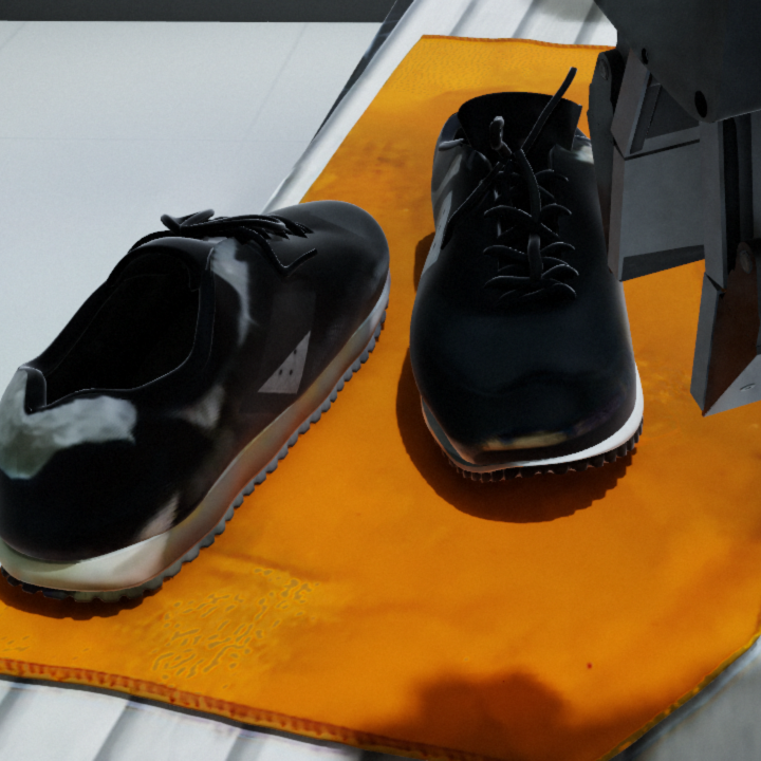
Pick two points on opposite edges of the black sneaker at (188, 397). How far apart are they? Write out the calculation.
Physical span ≈ 9.6 cm
Endpoints: (85, 301), (268, 472)
Span in pixels = √((268 − 85)² + (472 − 301)²) = 250 px
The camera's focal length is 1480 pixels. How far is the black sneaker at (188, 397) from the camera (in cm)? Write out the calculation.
Depth = focal length × physical span / span in pixels = 1480 × 9.6 / 250 = 56.8 cm
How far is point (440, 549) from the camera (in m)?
0.548
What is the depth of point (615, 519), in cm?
55.9
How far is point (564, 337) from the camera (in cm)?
56.0
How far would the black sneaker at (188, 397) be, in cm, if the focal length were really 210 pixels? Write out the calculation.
Depth = focal length × physical span / span in pixels = 210 × 9.6 / 250 = 8.1 cm
